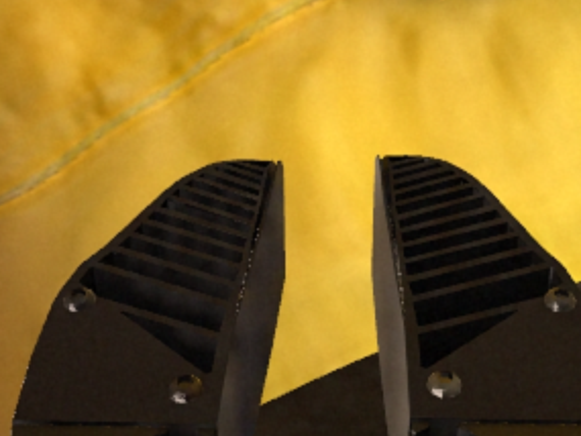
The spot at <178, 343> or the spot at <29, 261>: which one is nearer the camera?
The spot at <178, 343>
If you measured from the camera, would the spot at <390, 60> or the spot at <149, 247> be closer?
The spot at <149, 247>
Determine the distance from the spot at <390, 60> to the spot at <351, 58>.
10 mm
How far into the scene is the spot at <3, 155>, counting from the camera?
245 mm
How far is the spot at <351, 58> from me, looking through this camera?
249 mm
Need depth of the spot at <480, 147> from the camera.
245 mm
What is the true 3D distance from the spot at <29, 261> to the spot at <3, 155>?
30 mm
